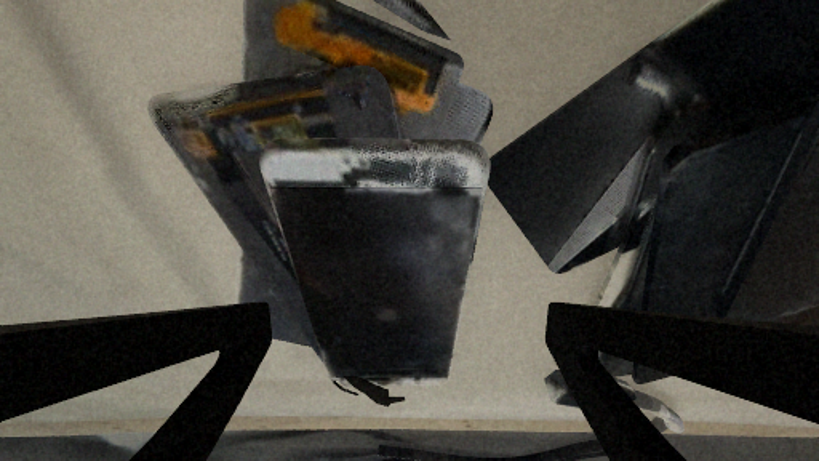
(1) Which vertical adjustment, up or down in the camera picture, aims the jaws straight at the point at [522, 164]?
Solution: up
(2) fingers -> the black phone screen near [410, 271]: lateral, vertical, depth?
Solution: 0.0 inches to the right, 0.3 inches up, 1.1 inches forward
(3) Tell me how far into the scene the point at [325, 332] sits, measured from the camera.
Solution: 5.1 inches
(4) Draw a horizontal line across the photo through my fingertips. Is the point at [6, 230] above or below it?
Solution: above
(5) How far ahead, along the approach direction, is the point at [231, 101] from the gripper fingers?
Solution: 0.2 inches
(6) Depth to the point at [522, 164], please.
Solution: 3.6 inches
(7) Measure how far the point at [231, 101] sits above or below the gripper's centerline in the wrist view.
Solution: 2.7 inches up
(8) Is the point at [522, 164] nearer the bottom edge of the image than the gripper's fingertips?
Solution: no
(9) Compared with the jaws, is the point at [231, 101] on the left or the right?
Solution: left
